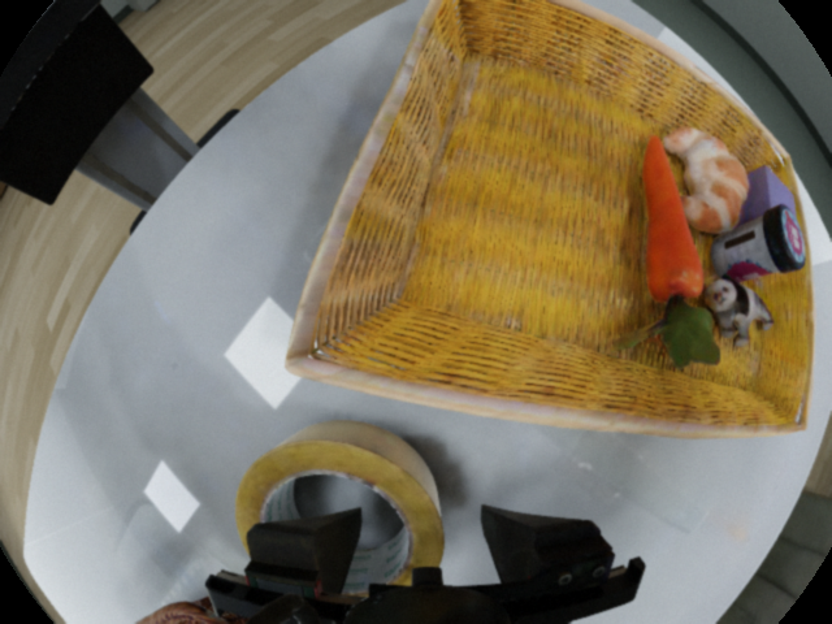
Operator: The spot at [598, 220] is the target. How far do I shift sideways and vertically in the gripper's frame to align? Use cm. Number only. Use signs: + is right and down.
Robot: [12.4, -18.5]
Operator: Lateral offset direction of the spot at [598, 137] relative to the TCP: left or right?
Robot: right
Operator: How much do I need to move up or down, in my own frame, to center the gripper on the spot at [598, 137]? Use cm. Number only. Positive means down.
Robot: -26.0
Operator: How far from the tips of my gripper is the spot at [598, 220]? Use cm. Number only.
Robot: 22.3
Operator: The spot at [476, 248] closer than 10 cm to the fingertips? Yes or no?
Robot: No.
